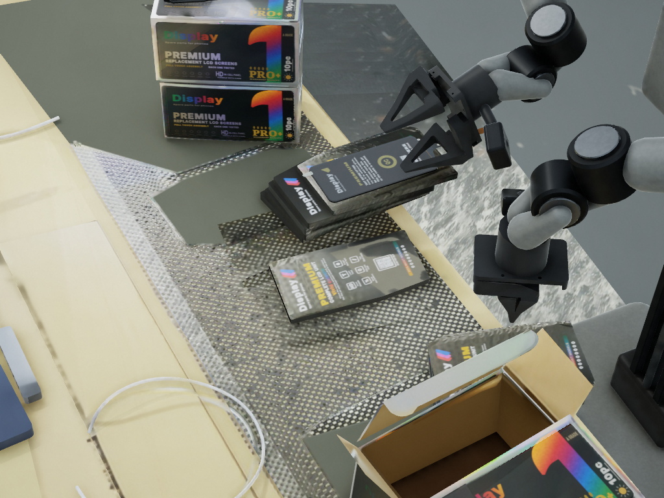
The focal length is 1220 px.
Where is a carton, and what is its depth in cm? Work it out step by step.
Pixel: (200, 56)
Edge pixels: (153, 43), (302, 43)
Apparent size = 302 - 153 = 149 px
Actual size ≈ 19.4 cm
Depth = focal length * actual size / apparent size = 1220 * 19.4 / 149 = 158.8 cm
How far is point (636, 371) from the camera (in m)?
2.070
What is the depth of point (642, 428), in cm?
210.4
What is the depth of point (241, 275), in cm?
152.2
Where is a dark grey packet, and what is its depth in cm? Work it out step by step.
Pixel: (390, 276)
Edge pixels: (278, 293), (419, 257)
Apparent size = sqrt((419 - 278)^2 + (293 - 257)^2) = 146 px
Actual size ≈ 18.7 cm
Depth = focal length * actual size / apparent size = 1220 * 18.7 / 146 = 156.3 cm
